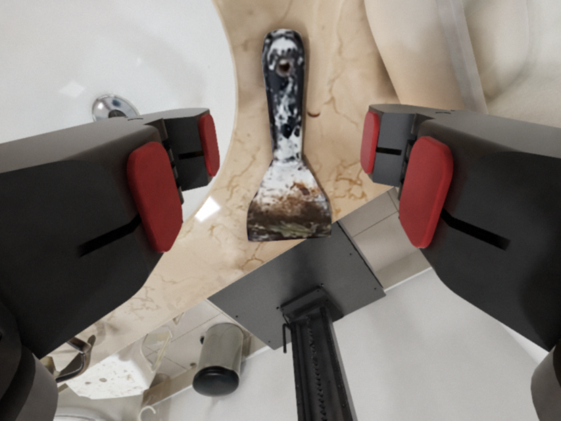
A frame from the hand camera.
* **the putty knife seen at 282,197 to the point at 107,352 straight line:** 36.6 centimeters
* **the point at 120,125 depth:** 9.1 centimeters
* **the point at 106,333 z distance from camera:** 34.8 centimeters
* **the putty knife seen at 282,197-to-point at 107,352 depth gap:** 11.8 centimeters
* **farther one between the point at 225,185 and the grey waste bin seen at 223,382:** the grey waste bin seen at 223,382
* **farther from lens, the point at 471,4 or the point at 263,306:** the point at 263,306
